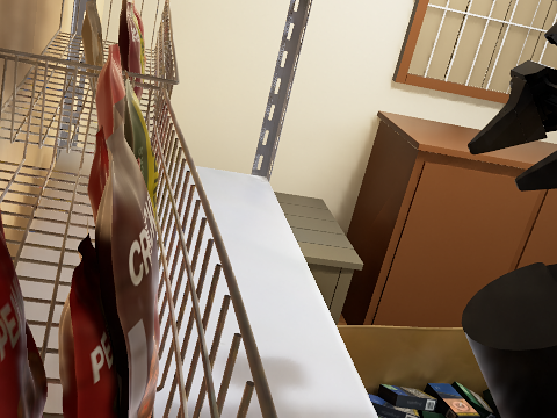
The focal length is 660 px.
**Question:** Need depth of the snack bag at 96,373 from the camera. [inches]
**Answer:** 8.2 inches

**Question:** Need depth of the small rectangular box at 461,410 from the camera. [inches]
**Answer:** 46.1 inches

**Question:** Need depth of the surface at 106,167 from the camera. [inches]
**Answer:** 13.5 inches

**Question:** Need depth of the surface at 434,367 from the camera. [inches]
**Answer:** 48.3 inches

